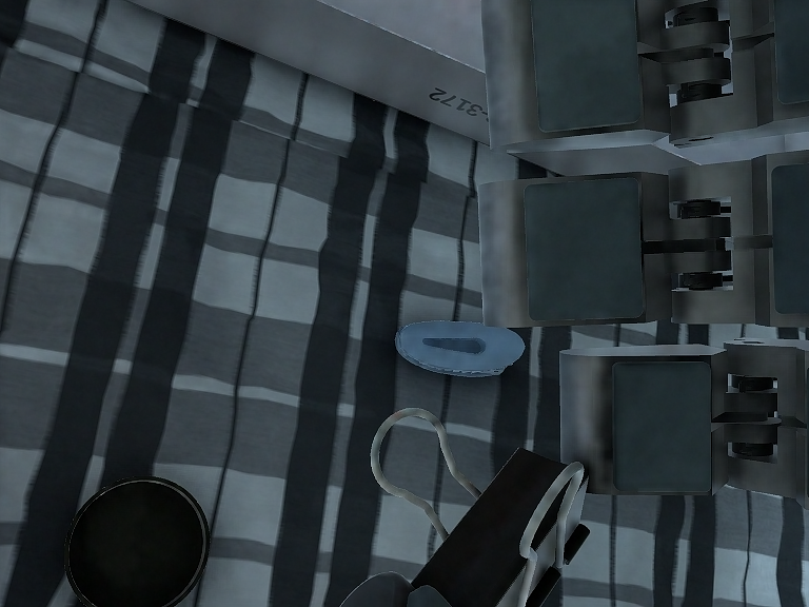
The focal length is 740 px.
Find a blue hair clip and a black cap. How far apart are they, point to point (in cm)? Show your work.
Blue hair clip: pixel (453, 346), depth ≈ 22.0 cm
Black cap: pixel (125, 547), depth ≈ 17.8 cm
Gap in the image plane ≈ 9.4 cm
Depth gap = 22.0 - 17.8 = 4.2 cm
Total distance = sqrt(gap in the image plane^2 + depth gap^2) = sqrt(9.4^2 + 4.2^2) = 10.3 cm
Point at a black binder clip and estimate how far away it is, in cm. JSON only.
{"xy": [547, 515], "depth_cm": 11.9}
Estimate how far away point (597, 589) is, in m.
0.224
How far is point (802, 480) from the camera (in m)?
0.123
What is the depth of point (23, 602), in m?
0.168
